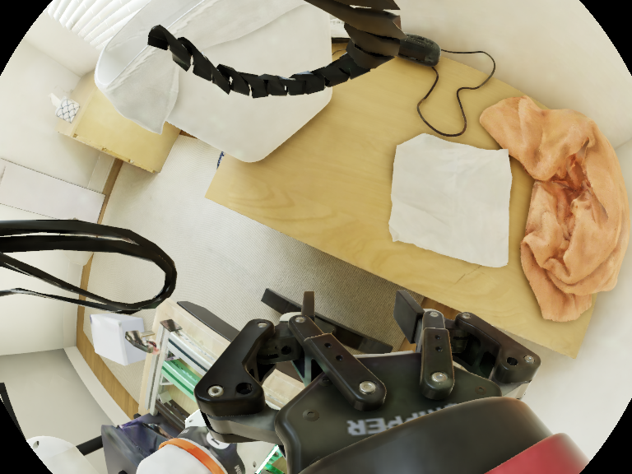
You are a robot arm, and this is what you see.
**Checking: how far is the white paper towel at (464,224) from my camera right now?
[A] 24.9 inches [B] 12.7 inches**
B

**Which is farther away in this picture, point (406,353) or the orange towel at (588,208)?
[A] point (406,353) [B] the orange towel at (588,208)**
B

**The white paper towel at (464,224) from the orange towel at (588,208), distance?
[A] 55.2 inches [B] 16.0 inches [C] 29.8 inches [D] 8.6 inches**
D

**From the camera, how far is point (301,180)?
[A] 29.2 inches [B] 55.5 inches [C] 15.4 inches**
C

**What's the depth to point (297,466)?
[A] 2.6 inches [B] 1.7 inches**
B

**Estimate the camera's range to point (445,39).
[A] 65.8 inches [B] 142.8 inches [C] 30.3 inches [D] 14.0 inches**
D

